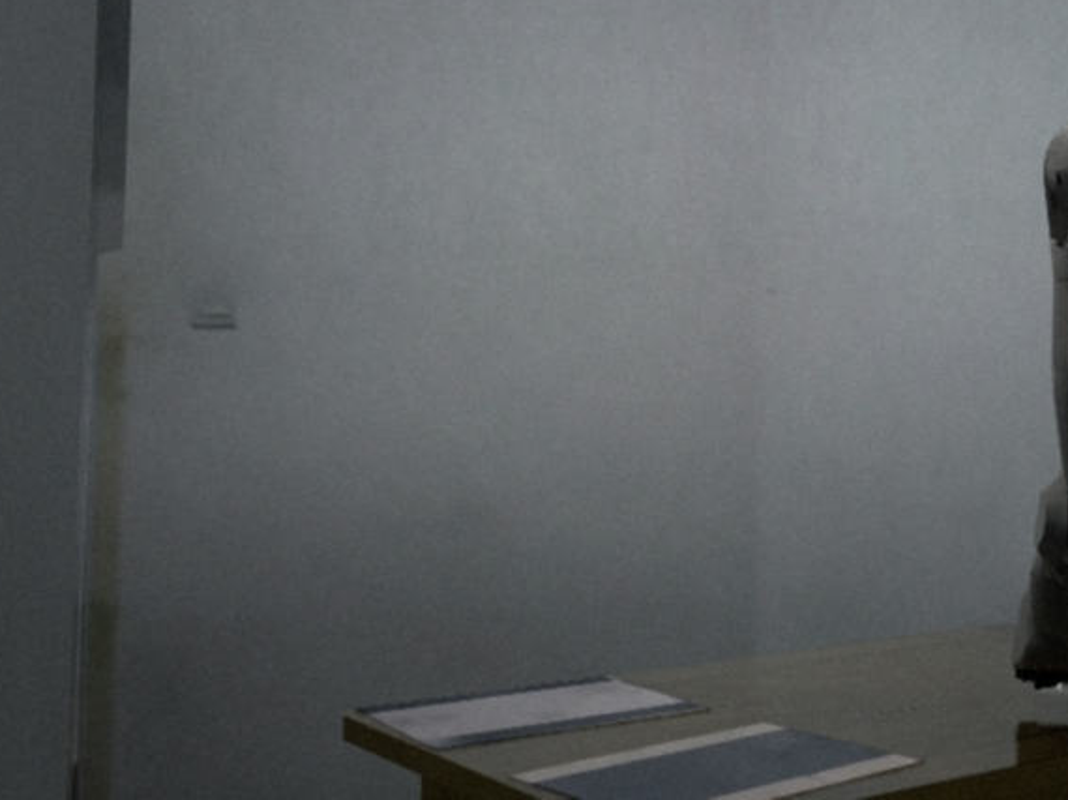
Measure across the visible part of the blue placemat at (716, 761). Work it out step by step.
Real span ≈ 44.4 cm
Opposite edges: (575, 761), (923, 761)
Span in the image = 923 - 575 = 348 px
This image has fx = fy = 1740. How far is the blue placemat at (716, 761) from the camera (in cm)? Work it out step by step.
Depth = focal length · real span / span in the image = 1740 · 44.4 / 348 = 222.0 cm
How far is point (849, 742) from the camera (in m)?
2.32
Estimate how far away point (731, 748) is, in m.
2.29
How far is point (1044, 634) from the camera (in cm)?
230.6
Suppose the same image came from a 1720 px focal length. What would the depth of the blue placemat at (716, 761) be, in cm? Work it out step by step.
Depth = focal length · real span / span in the image = 1720 · 44.4 / 348 = 219.4 cm
